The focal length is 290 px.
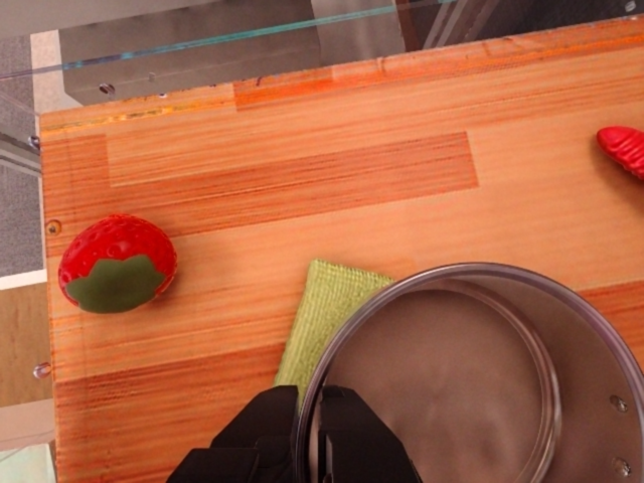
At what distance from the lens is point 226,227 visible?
14.3cm

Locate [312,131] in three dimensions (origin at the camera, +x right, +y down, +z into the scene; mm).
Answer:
(-5, -57, 149)

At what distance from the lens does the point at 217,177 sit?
0.146 meters

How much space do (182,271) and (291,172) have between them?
7.3 centimetres

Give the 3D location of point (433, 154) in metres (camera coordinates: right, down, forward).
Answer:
(0.057, -0.045, 0.147)

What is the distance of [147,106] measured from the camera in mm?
151

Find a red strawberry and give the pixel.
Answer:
(116,263)

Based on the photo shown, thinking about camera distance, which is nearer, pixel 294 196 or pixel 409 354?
pixel 409 354

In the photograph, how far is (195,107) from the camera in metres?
0.151

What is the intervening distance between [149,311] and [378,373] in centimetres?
11.1

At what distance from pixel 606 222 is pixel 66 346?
0.270 meters

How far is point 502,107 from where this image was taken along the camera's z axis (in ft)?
0.493

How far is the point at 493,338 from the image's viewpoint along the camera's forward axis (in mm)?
104

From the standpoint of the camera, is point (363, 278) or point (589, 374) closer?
point (589, 374)

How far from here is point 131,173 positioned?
14.6cm

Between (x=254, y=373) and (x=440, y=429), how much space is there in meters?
0.081

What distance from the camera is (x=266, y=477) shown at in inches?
1.82

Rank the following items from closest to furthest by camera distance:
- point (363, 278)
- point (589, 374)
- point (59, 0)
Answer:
point (589, 374), point (363, 278), point (59, 0)
